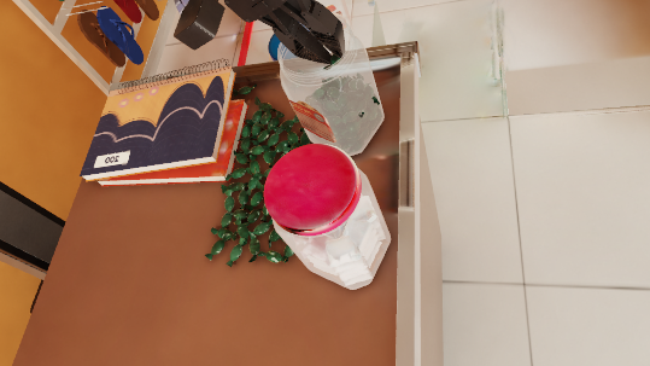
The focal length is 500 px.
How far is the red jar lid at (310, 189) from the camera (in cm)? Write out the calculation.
Actual size: about 11.4 cm
Endpoints: (264, 189), (361, 189)
Apparent size = 361 - 264 = 97 px
Depth = focal length * actual size / apparent size = 500 * 11.4 / 97 = 58.8 cm
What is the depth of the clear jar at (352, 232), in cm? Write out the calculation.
Actual size: about 12.5 cm
Endpoints: (301, 261), (382, 216)
Apparent size = sqrt((382 - 301)^2 + (261 - 216)^2) = 93 px
Depth = focal length * actual size / apparent size = 500 * 12.5 / 93 = 67.2 cm
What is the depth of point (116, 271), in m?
0.85
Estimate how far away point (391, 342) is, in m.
0.65
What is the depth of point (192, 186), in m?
0.89
